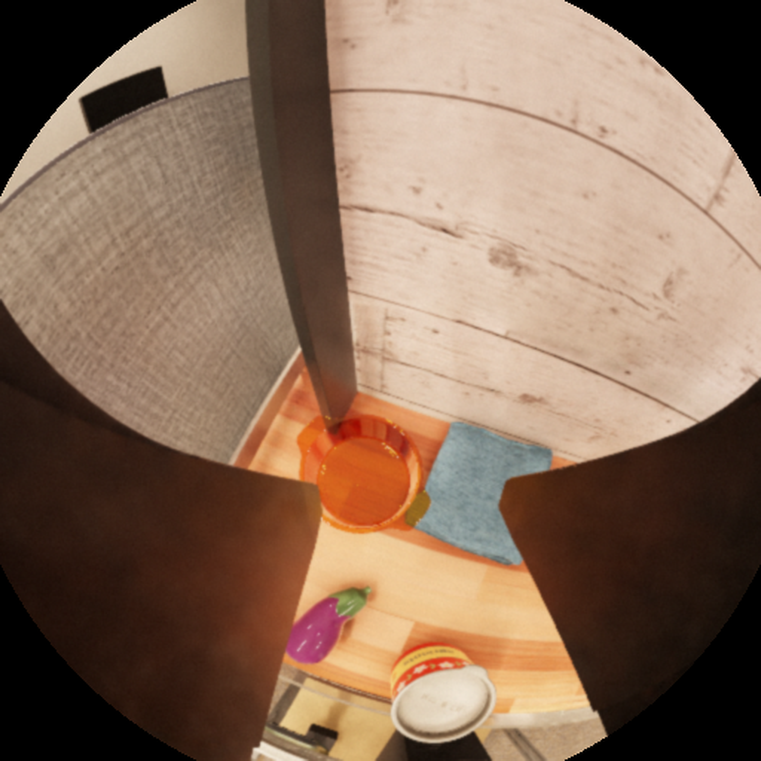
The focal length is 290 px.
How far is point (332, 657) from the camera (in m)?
0.146
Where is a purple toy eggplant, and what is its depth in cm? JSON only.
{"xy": [326, 629], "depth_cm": 13.8}
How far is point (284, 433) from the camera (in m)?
0.241
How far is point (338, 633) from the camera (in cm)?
14.1
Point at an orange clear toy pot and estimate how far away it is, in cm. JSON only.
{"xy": [366, 457], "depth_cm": 22.9}
